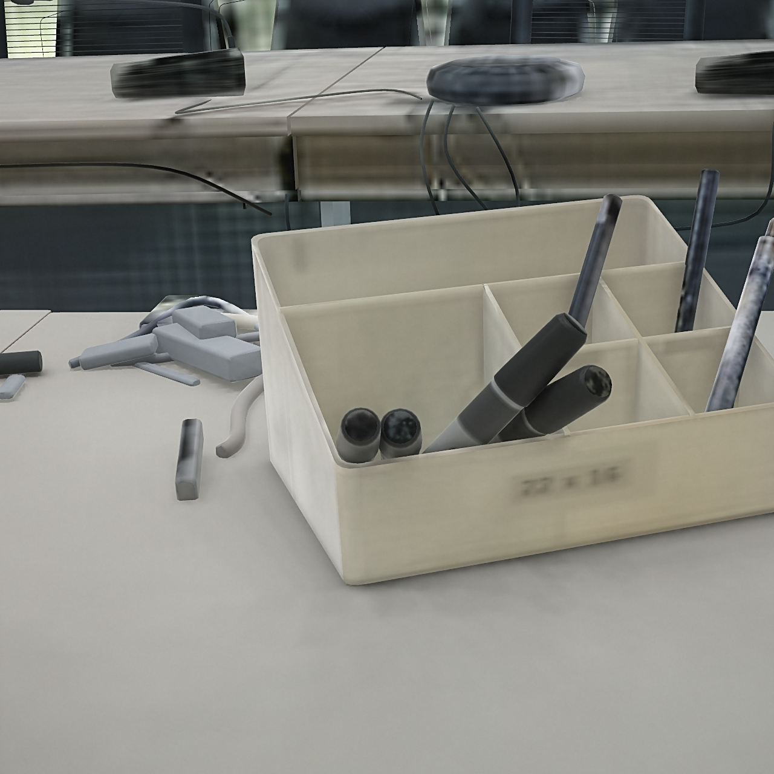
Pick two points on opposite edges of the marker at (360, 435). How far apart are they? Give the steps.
Real span: about 1.7 cm
Endpoints: (338, 432), (380, 438)
Apparent span = sqrt((380 - 338)^2 + (438 - 432)^2) = 42 px
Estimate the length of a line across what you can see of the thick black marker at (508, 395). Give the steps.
Real span: about 1.8 cm
Endpoints: (491, 380), (522, 408)
Apparent span = sqrt((522 - 491)^2 + (408 - 380)^2) = 42 px
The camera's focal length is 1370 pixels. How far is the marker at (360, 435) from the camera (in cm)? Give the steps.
Distance from the camera = focal length * real span / apparent span = 1370 * 1.7 / 42 = 55.5 cm
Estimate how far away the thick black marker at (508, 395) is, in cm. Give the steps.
Distance from the camera = focal length * real span / apparent span = 1370 * 1.8 / 42 = 58.7 cm
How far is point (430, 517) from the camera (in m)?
0.590
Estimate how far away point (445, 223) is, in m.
0.720
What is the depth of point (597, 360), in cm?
64.9
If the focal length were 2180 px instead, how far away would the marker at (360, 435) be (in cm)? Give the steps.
Distance from the camera = focal length * real span / apparent span = 2180 * 1.7 / 42 = 88.2 cm
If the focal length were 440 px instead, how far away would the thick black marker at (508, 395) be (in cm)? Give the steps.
Distance from the camera = focal length * real span / apparent span = 440 * 1.8 / 42 = 18.9 cm
